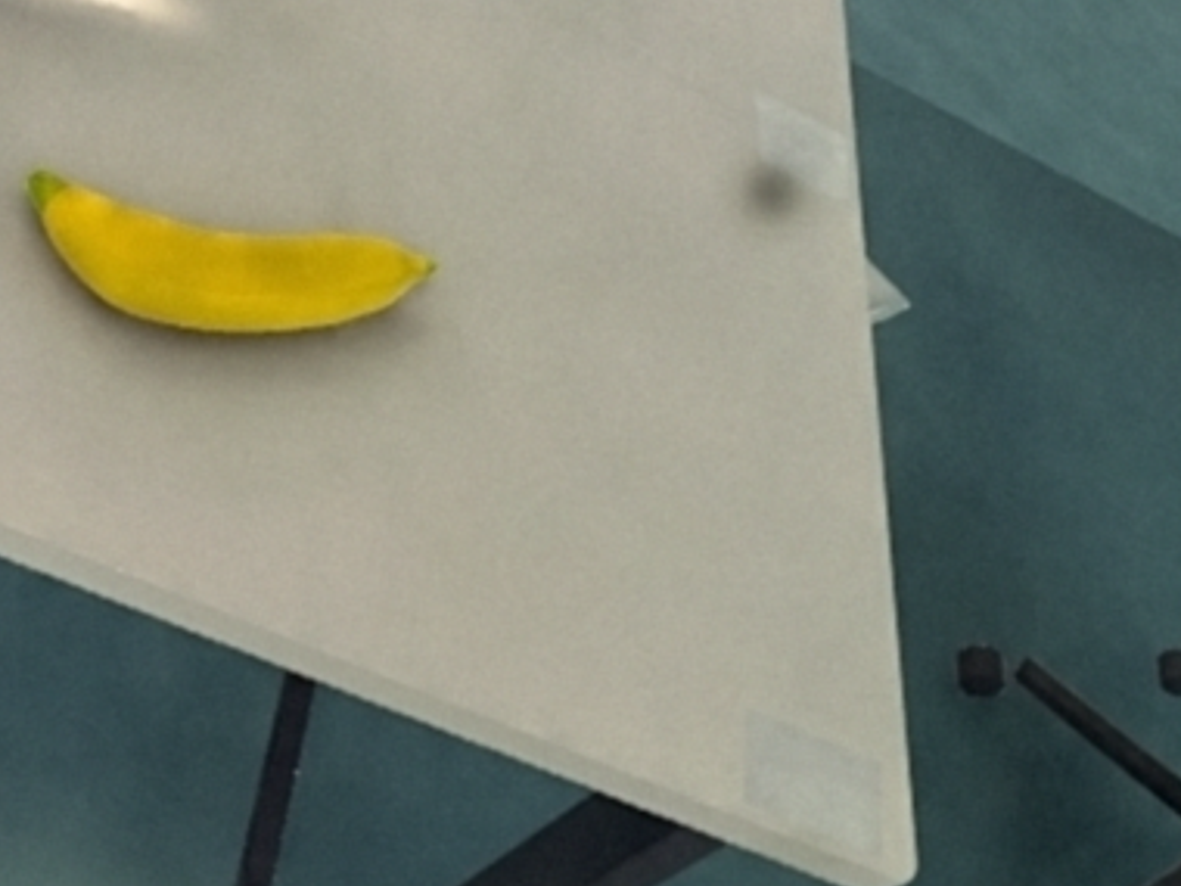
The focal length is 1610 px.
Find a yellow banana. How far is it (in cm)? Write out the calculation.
Location: (321, 272)
Opposite edges: (49, 233), (387, 304)
Size in pixels = sqrt((387 - 49)**2 + (304 - 233)**2) = 345 px
Physical size ~ 13.0 cm
Depth = focal length * physical size / size in pixels = 1610 * 13.0 / 345 = 60.7 cm
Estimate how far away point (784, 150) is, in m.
0.832
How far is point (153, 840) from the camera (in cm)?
129.4
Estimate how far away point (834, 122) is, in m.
0.869
